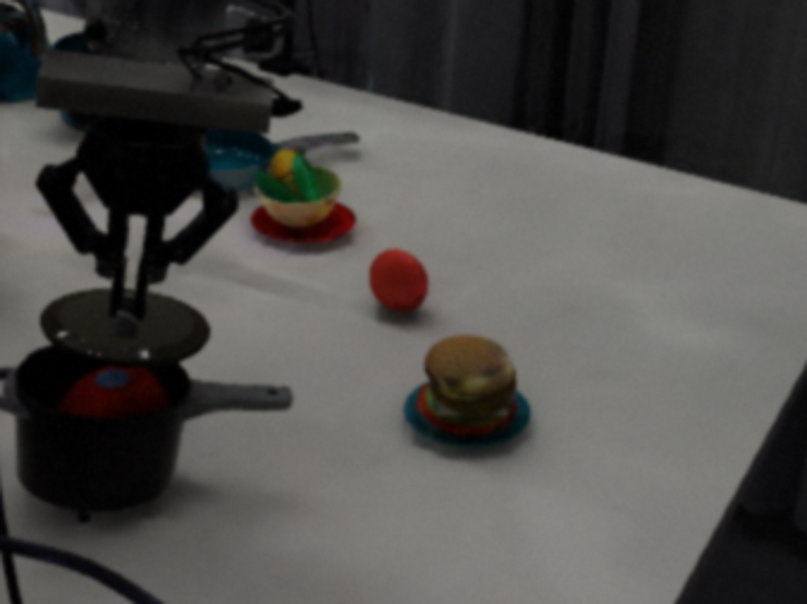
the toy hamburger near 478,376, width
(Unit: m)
approx. 0.066 m
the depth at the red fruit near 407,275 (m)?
approx. 1.275 m
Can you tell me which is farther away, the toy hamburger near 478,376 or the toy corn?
the toy corn
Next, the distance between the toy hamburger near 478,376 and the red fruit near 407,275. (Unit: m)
approx. 0.193 m
